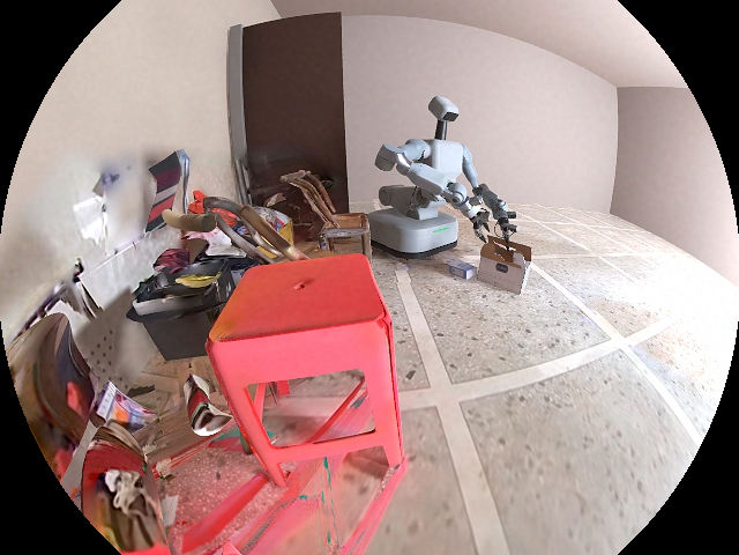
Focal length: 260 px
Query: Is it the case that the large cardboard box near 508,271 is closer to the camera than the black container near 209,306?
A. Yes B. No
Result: B. No
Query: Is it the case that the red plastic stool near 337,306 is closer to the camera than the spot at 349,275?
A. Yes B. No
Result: A. Yes
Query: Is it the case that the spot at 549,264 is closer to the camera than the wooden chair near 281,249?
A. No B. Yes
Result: A. No
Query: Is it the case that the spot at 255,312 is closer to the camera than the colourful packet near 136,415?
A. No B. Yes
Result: B. Yes
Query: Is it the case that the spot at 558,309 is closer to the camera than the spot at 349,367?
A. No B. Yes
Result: A. No
